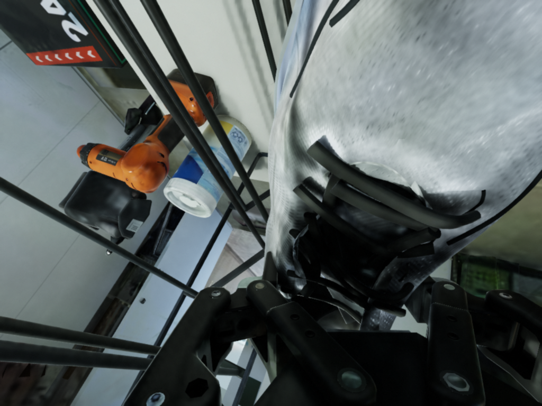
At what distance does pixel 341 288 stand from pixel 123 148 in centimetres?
72.9

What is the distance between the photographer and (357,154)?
0.268 feet

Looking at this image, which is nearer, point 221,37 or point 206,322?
point 206,322

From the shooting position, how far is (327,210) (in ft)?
0.32

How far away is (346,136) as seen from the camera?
7.9cm

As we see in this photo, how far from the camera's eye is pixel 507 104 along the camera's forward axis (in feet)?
0.20

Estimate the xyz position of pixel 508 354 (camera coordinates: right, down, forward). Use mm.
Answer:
(95, 61, 108)

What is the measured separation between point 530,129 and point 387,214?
40 millimetres

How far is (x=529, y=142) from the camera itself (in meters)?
0.07

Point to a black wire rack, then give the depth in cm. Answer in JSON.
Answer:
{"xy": [70, 358], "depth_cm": 16.5}

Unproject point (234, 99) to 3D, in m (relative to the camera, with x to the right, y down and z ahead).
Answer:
(-0.076, -0.214, 0.556)

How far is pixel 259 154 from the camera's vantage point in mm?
671

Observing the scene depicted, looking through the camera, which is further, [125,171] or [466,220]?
[125,171]

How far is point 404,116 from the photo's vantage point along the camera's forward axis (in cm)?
6.9

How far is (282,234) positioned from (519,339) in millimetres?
106

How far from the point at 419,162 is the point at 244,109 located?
21.09 inches

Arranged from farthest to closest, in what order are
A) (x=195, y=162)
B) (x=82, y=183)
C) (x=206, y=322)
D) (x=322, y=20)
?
(x=82, y=183), (x=195, y=162), (x=206, y=322), (x=322, y=20)

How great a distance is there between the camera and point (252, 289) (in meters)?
0.12
